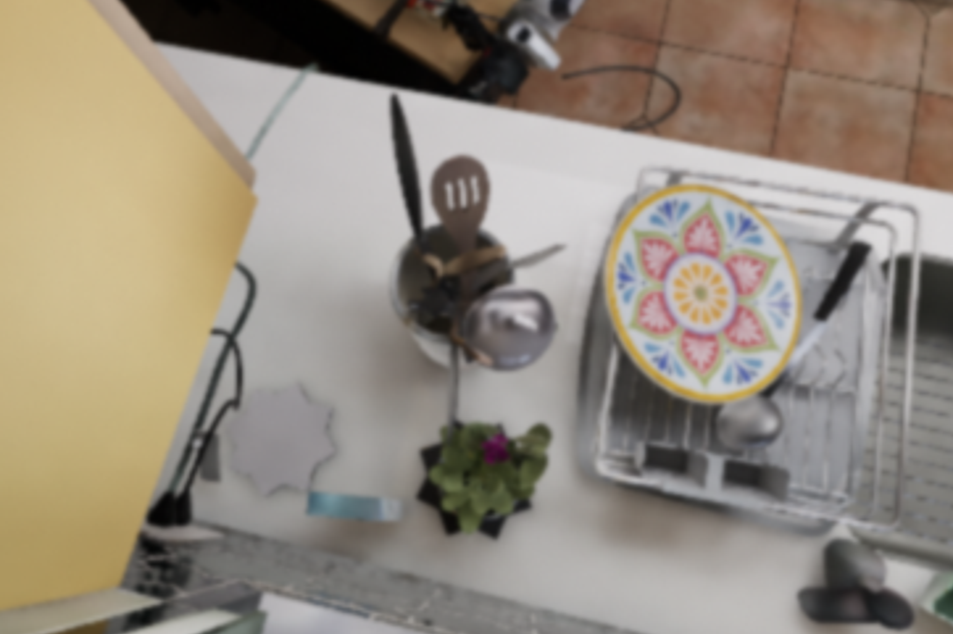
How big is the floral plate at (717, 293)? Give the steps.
Real size ~ 26.2 cm
Opposite edges: (651, 192), (752, 394)
Size in pixels = sqrt((752 - 651)**2 + (394 - 192)**2) = 226 px
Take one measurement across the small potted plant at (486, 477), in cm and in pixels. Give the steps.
Real size ~ 12.0 cm
Opposite edges: (429, 475), (539, 480)
Size in pixels = sqrt((539 - 429)**2 + (480 - 475)**2) = 110 px
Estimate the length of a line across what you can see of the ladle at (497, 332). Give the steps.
Real size ~ 8.7 cm
Opposite edges: (466, 344), (555, 310)
Size in pixels = sqrt((555 - 466)**2 + (344 - 310)**2) = 95 px
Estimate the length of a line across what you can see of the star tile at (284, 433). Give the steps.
Real size ~ 11.8 cm
Opposite edges: (252, 476), (310, 401)
Size in pixels = sqrt((310 - 252)**2 + (476 - 401)**2) = 95 px
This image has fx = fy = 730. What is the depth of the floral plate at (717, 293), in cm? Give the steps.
Depth = focal length * real size / size in pixels = 730 * 26.2 / 226 = 84.6 cm
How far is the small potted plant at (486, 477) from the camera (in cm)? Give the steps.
Depth = focal length * real size / size in pixels = 730 * 12.0 / 110 = 79.6 cm
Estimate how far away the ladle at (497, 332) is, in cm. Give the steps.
Depth = focal length * real size / size in pixels = 730 * 8.7 / 95 = 66.9 cm
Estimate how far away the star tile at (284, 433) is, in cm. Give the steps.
Depth = focal length * real size / size in pixels = 730 * 11.8 / 95 = 90.7 cm
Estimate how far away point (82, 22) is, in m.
0.34
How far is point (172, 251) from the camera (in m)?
0.45
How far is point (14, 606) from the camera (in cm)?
37.8
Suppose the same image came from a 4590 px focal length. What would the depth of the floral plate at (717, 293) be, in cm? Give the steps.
Depth = focal length * real size / size in pixels = 4590 * 26.2 / 226 = 532.1 cm
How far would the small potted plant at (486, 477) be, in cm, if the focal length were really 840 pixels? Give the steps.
Depth = focal length * real size / size in pixels = 840 * 12.0 / 110 = 91.6 cm
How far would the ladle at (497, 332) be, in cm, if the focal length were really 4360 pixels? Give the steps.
Depth = focal length * real size / size in pixels = 4360 * 8.7 / 95 = 399.3 cm
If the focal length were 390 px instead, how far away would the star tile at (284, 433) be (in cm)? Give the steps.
Depth = focal length * real size / size in pixels = 390 * 11.8 / 95 = 48.4 cm
